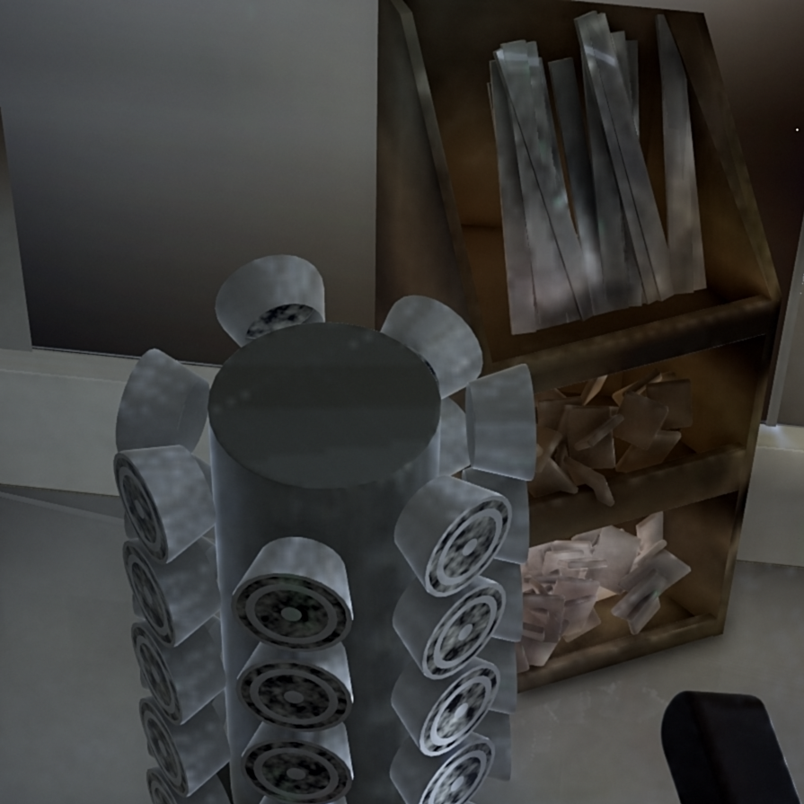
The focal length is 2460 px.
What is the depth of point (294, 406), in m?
1.106
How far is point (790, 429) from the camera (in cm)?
142.6
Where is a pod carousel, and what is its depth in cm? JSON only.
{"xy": [322, 455], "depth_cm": 108.6}
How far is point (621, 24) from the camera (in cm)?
120.5
